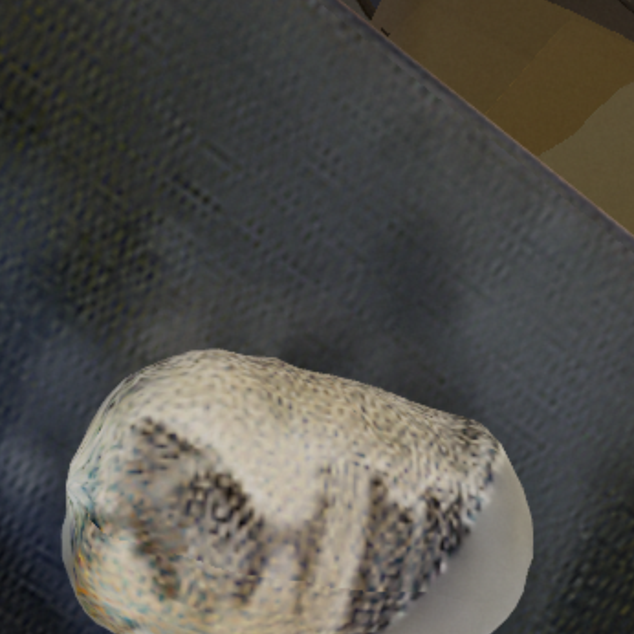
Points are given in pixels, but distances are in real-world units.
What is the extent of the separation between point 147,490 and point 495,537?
38 mm

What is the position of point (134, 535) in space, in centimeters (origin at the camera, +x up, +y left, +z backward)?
(-2.3, 1.9, -10.1)

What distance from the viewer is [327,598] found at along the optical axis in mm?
104

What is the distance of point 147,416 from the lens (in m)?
0.101

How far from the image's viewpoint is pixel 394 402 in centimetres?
11.0

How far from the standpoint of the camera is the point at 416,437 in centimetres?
10.8

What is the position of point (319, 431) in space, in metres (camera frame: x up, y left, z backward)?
(-0.012, 0.000, -0.103)

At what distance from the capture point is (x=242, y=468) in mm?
101

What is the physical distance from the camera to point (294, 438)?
10.3 cm

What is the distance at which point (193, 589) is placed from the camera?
101mm

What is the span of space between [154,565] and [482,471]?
37 millimetres

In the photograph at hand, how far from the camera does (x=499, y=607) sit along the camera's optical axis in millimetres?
112

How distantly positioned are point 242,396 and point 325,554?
0.019 meters

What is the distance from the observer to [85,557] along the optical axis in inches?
4.04

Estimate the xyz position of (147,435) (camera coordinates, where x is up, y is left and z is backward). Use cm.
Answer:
(-1.2, 1.8, -10.1)
